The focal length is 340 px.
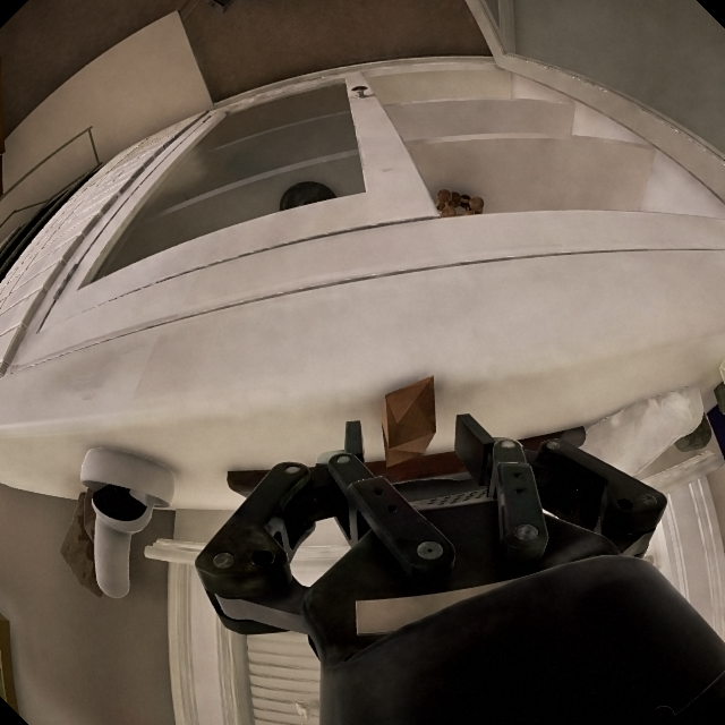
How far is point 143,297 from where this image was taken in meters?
0.262

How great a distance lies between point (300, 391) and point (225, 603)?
0.387 ft

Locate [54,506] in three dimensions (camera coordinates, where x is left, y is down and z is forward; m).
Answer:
(0.654, 0.307, 0.463)

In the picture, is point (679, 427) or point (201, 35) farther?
point (201, 35)

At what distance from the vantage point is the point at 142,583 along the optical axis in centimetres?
37.3

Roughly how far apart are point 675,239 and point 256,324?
35.7 centimetres

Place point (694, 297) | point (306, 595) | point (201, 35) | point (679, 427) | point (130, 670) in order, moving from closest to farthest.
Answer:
1. point (306, 595)
2. point (694, 297)
3. point (679, 427)
4. point (130, 670)
5. point (201, 35)

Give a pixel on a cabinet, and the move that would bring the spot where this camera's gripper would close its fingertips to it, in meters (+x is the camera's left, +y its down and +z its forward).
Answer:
[179,215], offset (0.268, -0.232, 0.210)

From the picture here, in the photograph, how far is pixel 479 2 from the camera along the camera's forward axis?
0.522m

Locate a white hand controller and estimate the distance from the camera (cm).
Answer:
(120, 494), 24.6 cm

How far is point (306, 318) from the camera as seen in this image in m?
0.201

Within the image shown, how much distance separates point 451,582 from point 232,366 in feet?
0.546

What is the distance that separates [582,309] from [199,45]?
1326 mm

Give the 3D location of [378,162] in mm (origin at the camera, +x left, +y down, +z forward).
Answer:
(-17, -207, 310)

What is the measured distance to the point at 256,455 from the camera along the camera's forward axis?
0.762ft

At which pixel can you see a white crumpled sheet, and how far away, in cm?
(656, 416), 21.4 cm

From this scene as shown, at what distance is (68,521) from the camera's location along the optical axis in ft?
1.451

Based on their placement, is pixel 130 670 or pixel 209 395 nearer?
pixel 209 395

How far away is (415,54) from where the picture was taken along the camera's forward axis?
79.8 centimetres

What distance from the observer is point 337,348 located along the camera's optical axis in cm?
18.5
